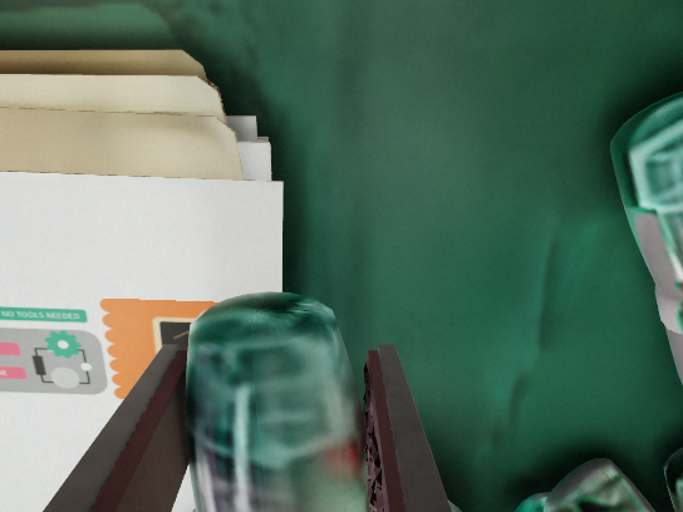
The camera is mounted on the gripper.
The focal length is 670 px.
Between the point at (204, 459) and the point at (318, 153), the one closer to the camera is the point at (204, 459).
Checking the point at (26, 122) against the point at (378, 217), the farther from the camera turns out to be the point at (378, 217).
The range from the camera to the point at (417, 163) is 7.6in.
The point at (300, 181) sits 7.8in from the camera.
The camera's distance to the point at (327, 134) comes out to 7.4in.
